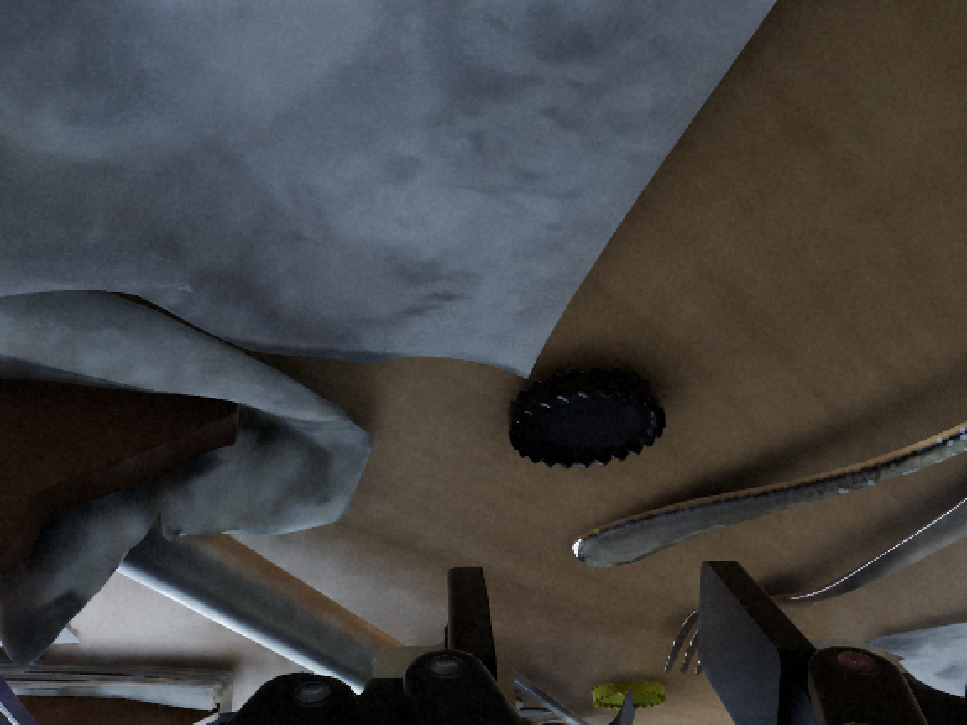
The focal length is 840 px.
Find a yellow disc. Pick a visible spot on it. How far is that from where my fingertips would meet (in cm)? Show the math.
Where the fingertips would meet: at (588, 604), depth ~ 16.5 cm
Yellow disc: at (615, 693), depth ~ 37.3 cm
Ahead = object depth - fingertip depth = 37.3 - 16.5 = 20.8 cm
Right of the fingertips ~ 5.6 cm
Down from the fingertips ~ 9.9 cm
Straight-line distance = sqrt(ahead**2 + right**2 + down**2) = sqrt(20.8**2 + 5.6**2 + 9.9**2) = 23.7 cm
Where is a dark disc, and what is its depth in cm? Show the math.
Location: (591, 432)
Opposite edges: (507, 423), (664, 411)
Apparent size = sqrt((664 - 507)**2 + (423 - 411)**2) = 157 px
True size ~ 3.1 cm
Depth = focal length * true size / apparent size = 840 * 3.1 / 157 = 16.6 cm
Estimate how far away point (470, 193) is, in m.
0.12
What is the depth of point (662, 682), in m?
0.38
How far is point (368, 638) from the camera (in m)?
0.24
